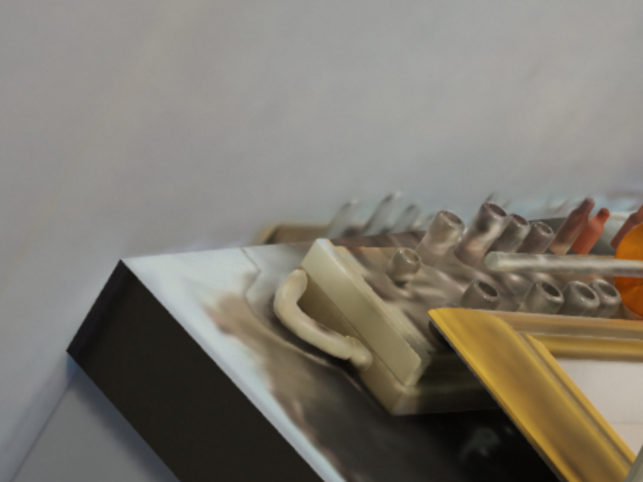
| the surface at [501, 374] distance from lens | 492 millimetres |
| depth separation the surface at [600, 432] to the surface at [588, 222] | 149 millimetres |
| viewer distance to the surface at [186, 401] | 509 millimetres |
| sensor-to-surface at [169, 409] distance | 512 millimetres |
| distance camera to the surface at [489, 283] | 579 millimetres |
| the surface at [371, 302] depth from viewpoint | 529 millimetres |
